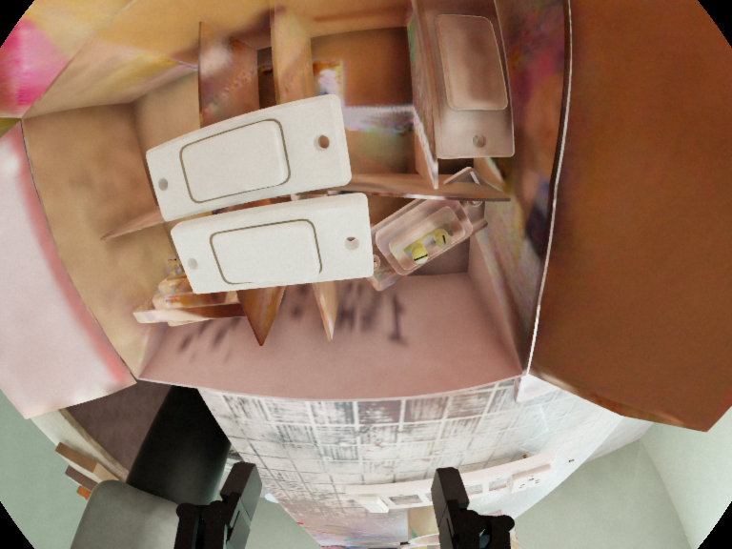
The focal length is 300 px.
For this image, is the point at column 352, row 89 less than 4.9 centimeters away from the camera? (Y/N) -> N
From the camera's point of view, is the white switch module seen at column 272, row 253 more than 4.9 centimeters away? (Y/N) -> Y
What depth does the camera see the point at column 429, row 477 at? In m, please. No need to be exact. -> 0.27 meters
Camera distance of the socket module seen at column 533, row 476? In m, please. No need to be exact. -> 0.22 meters
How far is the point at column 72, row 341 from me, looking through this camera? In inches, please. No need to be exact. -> 3 inches
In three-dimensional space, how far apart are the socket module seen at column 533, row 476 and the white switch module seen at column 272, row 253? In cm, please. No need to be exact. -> 32 centimeters
